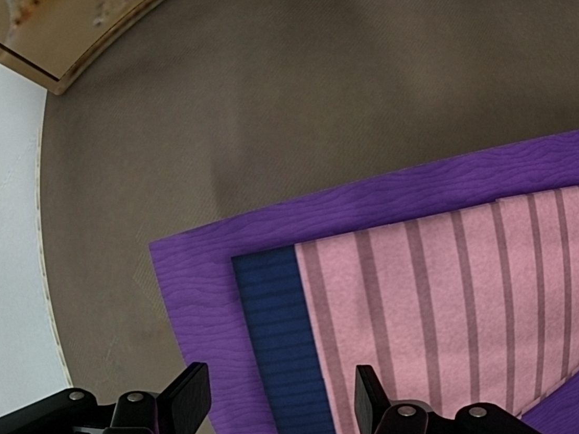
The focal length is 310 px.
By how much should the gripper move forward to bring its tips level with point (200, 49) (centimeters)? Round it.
It's 13 centimeters.
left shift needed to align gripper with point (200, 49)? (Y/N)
Y
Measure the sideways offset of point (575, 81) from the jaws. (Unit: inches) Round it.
That's 13 inches to the right.
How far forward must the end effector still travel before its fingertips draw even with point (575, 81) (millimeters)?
127 millimeters forward.
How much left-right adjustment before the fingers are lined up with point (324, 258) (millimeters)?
19 millimeters to the right or so.
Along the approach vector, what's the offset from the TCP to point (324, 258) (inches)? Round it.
1 inch ahead.
